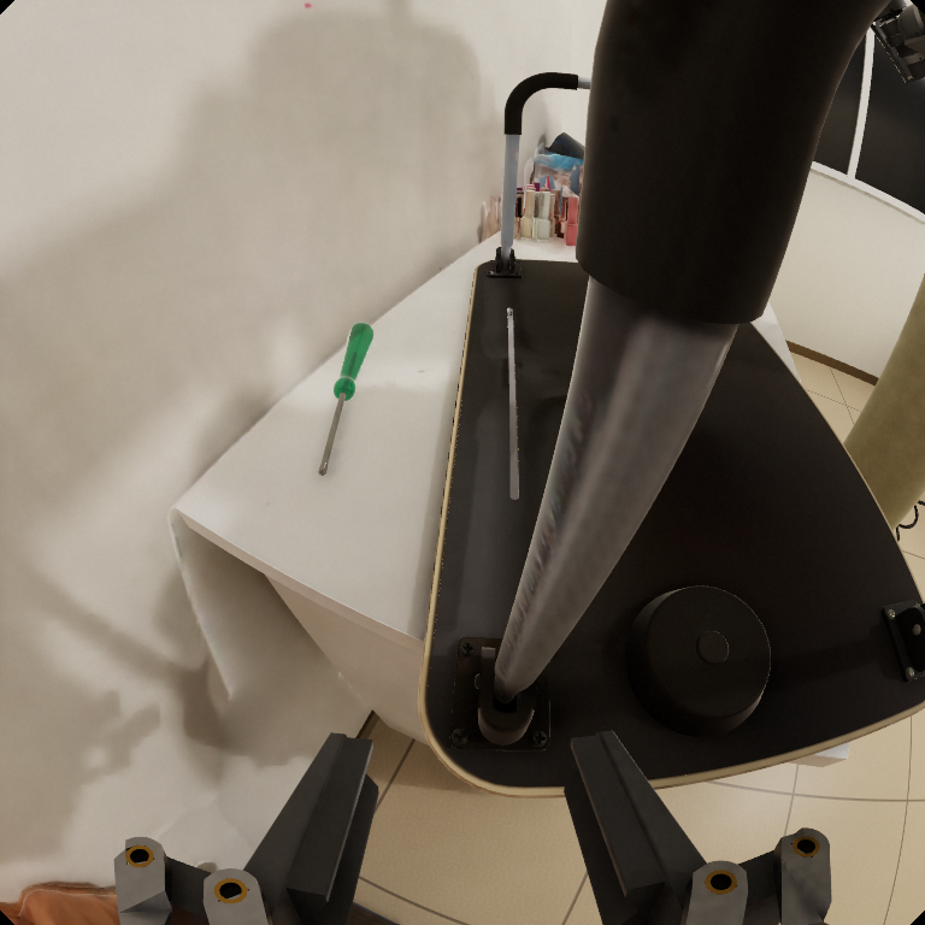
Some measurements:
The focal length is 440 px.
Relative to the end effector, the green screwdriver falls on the left.
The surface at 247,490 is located 10 inches from the end effector's fingertips.
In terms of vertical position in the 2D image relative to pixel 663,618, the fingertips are further down.
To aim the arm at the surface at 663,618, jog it 4 inches to the right and 0 inches up.
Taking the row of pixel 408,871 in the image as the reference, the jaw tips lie above it.
